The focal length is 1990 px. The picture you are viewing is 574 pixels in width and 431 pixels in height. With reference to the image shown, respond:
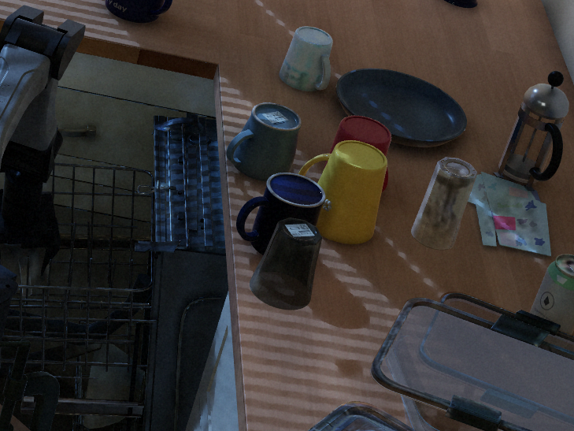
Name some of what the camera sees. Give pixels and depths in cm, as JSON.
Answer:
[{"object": "dark plate", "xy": [363, 92], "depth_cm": 321.3}, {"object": "clear glass", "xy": [291, 287], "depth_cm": 263.2}, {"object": "light blue mug", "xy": [278, 131], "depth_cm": 287.0}, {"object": "clear lid", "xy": [468, 365], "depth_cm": 251.9}, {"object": "dishwasher rack", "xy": [98, 330], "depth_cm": 309.7}, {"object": "yellow mug", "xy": [344, 217], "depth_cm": 280.8}]

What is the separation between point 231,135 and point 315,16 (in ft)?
1.61

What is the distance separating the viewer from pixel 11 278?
8.354ft

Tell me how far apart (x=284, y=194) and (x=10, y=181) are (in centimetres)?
43.9

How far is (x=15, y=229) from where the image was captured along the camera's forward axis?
117.06 inches

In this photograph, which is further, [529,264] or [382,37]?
[382,37]

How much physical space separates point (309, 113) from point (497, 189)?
31.6 centimetres

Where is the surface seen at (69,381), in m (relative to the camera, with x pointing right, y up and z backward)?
(-0.382, -0.292, -3.500)

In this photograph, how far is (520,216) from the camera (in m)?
3.02

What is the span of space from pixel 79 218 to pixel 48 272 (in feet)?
0.68

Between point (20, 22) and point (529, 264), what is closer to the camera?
point (20, 22)

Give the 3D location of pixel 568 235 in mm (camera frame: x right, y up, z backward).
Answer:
(425, -31, -3014)

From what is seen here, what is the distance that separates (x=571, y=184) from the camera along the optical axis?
3152 mm

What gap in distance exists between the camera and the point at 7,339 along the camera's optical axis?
2.98m

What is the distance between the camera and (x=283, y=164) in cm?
290.2

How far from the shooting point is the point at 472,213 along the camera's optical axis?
117.88 inches

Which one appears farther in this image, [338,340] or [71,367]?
[71,367]

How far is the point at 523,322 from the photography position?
8.596ft
